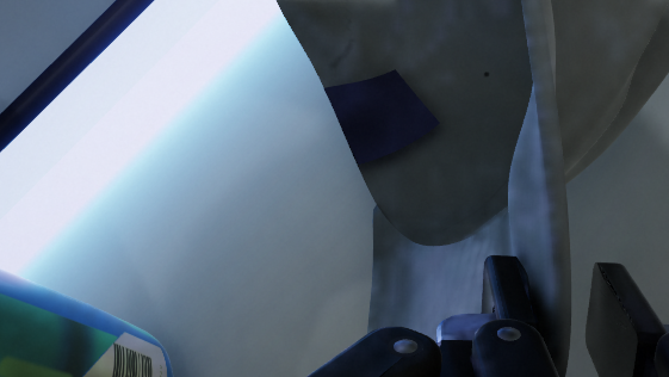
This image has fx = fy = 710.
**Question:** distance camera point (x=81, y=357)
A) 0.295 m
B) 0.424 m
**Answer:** A

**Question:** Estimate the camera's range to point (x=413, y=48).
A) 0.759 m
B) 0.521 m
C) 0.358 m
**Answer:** C

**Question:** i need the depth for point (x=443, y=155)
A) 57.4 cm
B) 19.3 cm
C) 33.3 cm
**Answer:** C

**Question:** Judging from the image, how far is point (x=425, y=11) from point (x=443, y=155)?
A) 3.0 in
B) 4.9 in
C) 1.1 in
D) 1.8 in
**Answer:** A

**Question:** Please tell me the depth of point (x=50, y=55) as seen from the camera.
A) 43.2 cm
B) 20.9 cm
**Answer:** A

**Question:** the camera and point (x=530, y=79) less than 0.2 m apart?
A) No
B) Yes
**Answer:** A

